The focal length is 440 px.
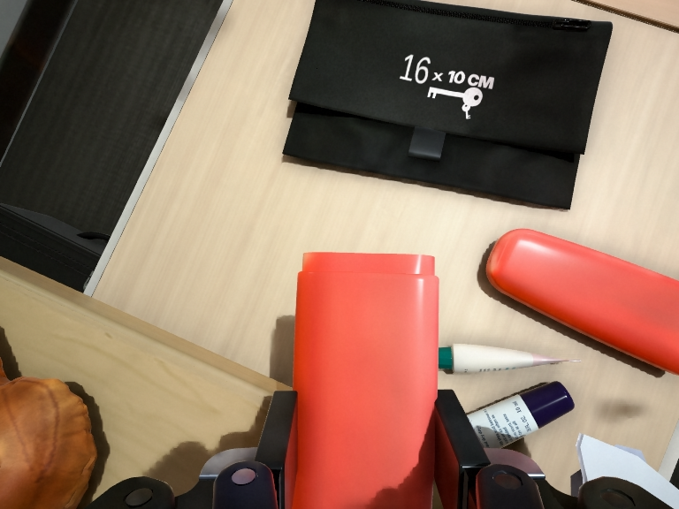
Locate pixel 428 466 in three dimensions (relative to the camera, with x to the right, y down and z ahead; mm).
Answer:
(24, 58, 121)

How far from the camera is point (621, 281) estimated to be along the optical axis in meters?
0.220

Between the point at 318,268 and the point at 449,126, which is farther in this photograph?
the point at 449,126

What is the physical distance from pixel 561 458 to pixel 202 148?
272 mm

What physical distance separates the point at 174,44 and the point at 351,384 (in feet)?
3.813

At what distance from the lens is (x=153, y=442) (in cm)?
18.6

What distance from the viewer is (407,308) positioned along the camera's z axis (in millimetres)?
128

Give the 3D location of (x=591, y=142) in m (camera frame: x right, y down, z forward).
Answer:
(0.142, -0.063, 0.248)

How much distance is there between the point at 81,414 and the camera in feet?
0.564

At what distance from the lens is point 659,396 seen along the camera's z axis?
0.229 m

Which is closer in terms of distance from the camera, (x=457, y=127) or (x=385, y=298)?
(x=385, y=298)

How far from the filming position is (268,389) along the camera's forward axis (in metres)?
0.188

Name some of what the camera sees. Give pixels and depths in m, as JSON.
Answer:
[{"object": "black pouch", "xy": [395, 117], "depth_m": 0.257}]

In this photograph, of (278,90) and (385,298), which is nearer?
(385,298)

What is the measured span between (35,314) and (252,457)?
0.154 m

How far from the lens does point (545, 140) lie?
0.241 metres

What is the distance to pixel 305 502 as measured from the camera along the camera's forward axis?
0.124m
